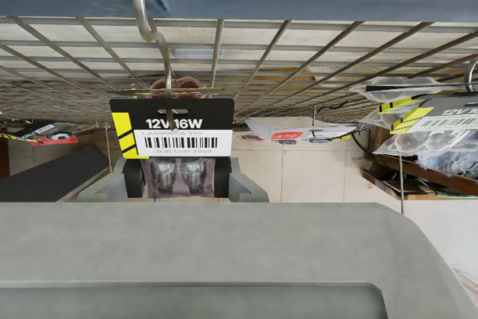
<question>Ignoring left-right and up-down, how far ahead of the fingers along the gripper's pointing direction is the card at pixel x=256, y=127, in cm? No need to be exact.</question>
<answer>33cm</answer>
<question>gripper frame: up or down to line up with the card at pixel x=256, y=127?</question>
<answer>down</answer>
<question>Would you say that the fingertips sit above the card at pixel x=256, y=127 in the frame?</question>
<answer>no</answer>
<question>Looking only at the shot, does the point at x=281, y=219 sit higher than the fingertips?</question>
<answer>no</answer>
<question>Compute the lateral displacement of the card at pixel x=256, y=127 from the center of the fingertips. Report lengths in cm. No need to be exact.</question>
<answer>11cm to the right</answer>
